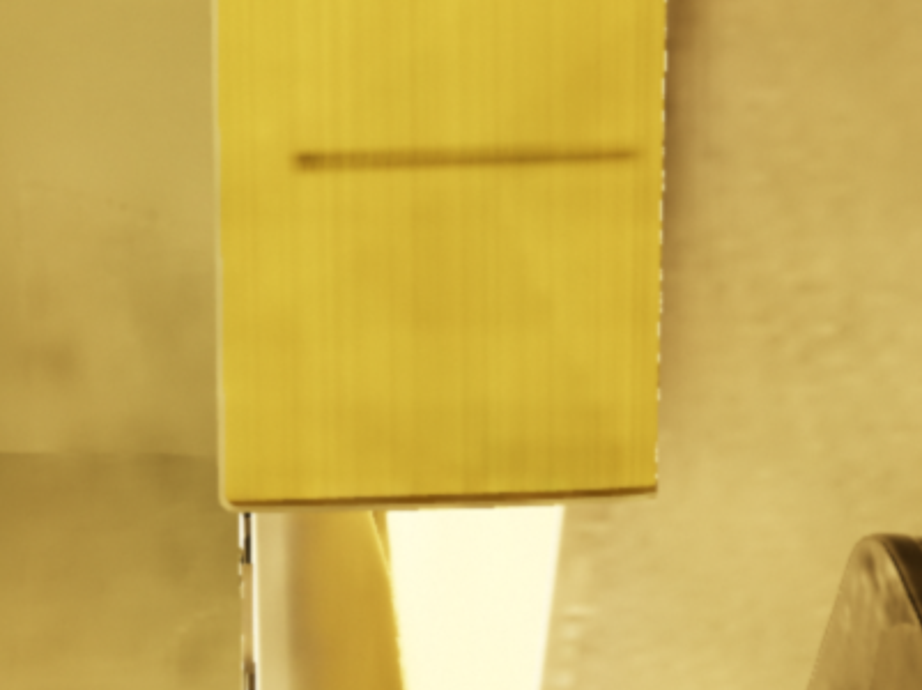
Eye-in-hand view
end effector advance needed to reach the surface at (688, 35) ... 38 millimeters.
fingertips to the surface at (396, 684) along approach axis ... 120 millimeters.
the surface at (688, 35) lateral position vs fingertips ... 28 millimeters right.
left/right shift for the surface at (396, 684) ... 23 millimeters right.
